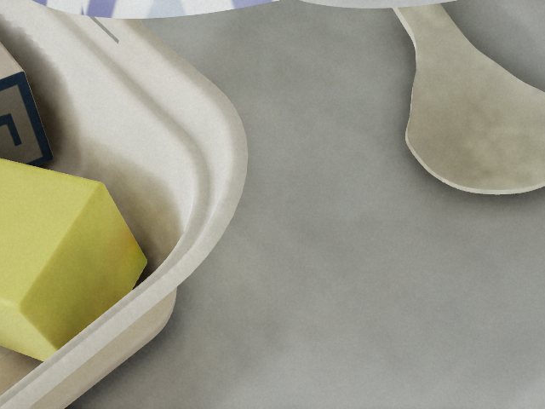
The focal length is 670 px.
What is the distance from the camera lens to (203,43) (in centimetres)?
21.0

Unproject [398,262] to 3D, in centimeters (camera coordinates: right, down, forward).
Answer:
(2.8, 1.3, 15.1)

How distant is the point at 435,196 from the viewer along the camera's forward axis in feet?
0.528

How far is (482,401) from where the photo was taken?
13.0 cm

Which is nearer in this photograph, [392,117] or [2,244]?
[2,244]

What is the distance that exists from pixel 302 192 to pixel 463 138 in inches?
1.68

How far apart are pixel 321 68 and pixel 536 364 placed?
4.01 inches

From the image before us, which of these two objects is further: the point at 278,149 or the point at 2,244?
the point at 278,149

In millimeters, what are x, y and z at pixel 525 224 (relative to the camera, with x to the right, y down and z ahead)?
(58, 5, 152)

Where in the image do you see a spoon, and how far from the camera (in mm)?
[461, 98], 173 mm

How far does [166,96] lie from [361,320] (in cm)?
6.3

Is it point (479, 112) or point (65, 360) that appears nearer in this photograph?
point (65, 360)

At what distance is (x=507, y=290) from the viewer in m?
0.143

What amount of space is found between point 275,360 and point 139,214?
0.151 ft

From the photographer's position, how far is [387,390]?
13.4 centimetres

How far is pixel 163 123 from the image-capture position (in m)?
0.130

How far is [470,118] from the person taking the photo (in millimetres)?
171

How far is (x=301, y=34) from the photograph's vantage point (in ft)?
0.675
